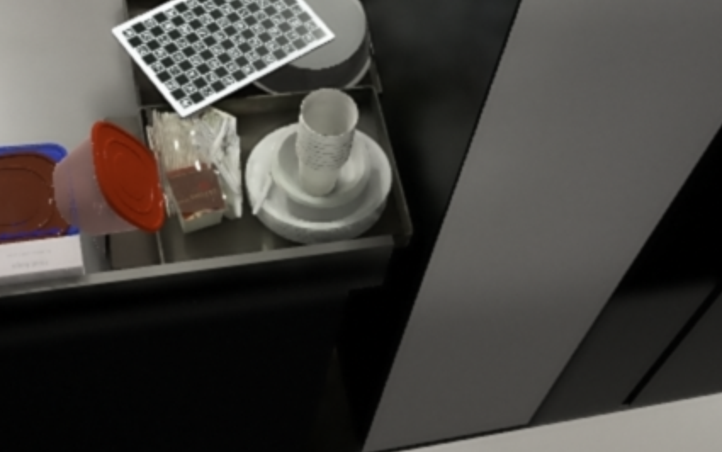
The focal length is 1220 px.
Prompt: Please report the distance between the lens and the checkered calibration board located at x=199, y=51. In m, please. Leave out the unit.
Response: 1.99

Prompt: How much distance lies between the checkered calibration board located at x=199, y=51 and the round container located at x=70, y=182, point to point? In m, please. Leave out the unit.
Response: 0.33

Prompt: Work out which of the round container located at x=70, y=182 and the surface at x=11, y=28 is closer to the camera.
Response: round container located at x=70, y=182

